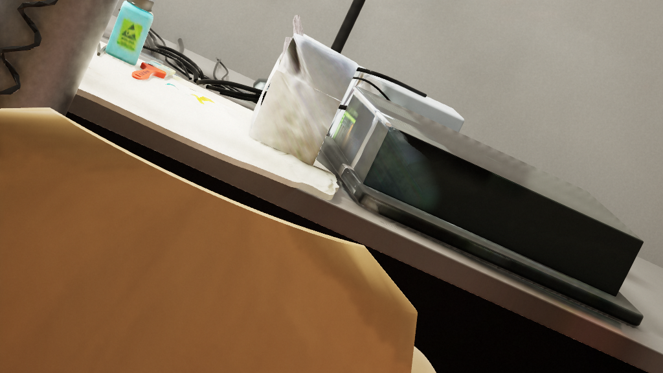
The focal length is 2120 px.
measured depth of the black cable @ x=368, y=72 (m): 3.11
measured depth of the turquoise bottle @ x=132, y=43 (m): 2.91
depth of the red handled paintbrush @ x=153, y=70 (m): 2.91
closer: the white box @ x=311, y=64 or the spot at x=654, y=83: white box @ x=311, y=64
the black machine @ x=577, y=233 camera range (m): 2.80
